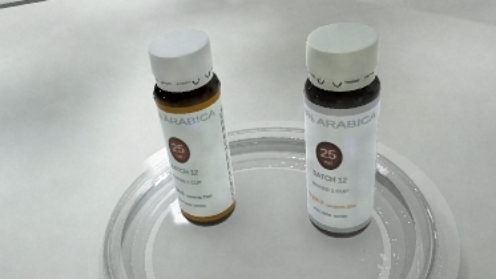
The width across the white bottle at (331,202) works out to 2 cm.
